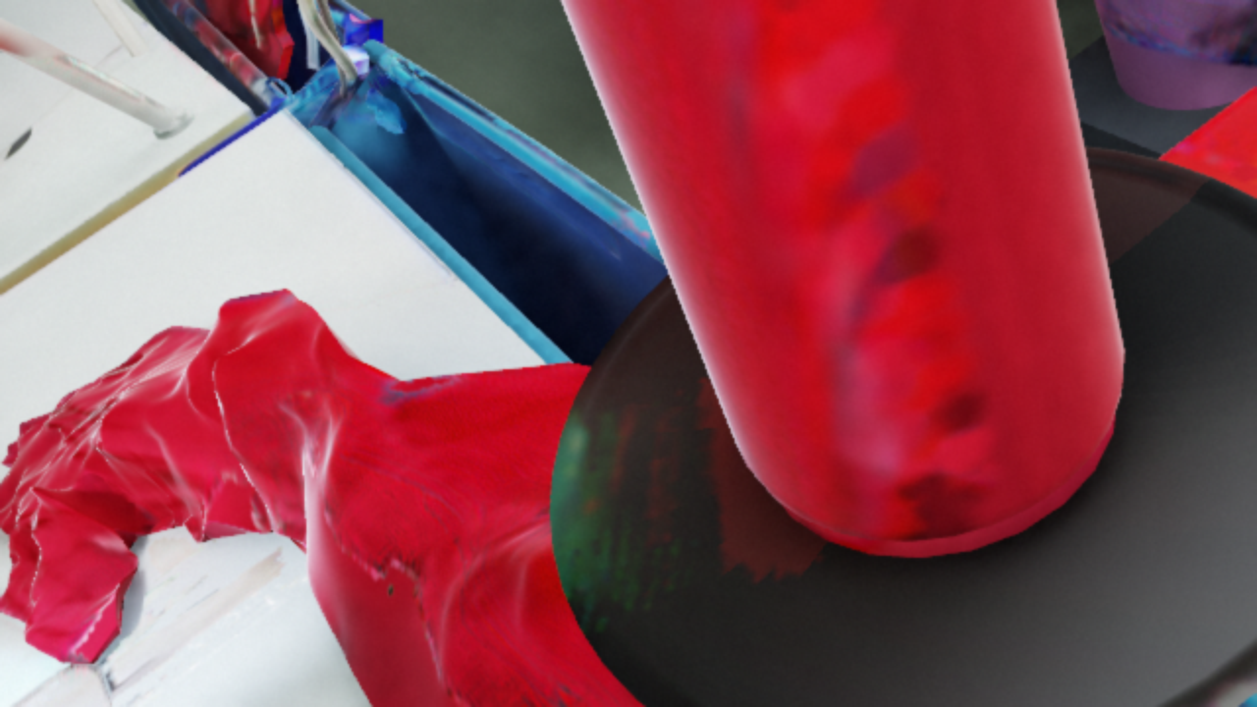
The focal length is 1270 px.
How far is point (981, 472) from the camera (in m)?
0.145
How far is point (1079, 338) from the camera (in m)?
0.142
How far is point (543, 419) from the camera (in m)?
0.509
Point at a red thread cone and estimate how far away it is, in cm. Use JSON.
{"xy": [918, 150], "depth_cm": 11.7}
